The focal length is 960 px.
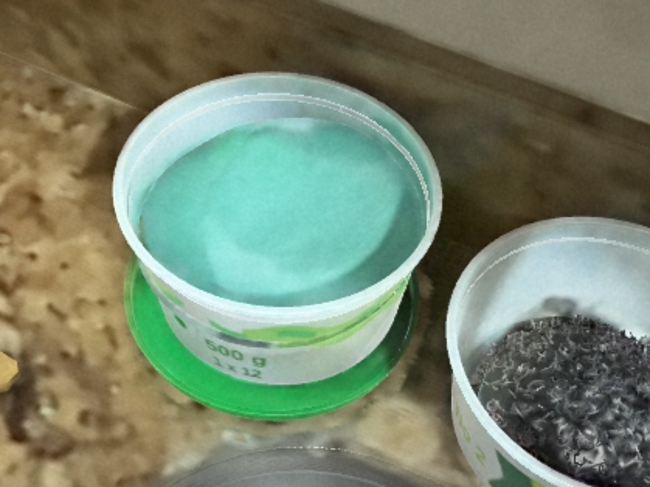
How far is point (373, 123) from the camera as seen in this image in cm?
37.3

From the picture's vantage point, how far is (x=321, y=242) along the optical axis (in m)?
0.355

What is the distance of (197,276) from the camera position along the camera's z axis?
34.4 centimetres

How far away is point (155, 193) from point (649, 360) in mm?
190

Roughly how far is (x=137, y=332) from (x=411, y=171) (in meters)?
0.121

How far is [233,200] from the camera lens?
1.202 ft

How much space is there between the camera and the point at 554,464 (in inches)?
12.36

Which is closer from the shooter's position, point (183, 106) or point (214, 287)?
point (214, 287)

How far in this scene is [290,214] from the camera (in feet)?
1.194

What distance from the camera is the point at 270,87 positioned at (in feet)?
1.236

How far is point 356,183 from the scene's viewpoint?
0.373 meters

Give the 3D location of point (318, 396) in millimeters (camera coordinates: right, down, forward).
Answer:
(-2, 57, 359)

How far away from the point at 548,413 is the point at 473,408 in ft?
0.107

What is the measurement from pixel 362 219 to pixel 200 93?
77mm

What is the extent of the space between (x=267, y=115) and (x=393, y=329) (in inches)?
3.87

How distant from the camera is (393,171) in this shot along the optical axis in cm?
37.0

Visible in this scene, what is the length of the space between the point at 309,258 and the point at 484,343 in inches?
3.22

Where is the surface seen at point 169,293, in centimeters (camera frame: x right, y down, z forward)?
(-5.3, 1.7, 33.0)

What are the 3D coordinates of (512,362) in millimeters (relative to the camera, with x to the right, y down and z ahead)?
(66, 42, 336)
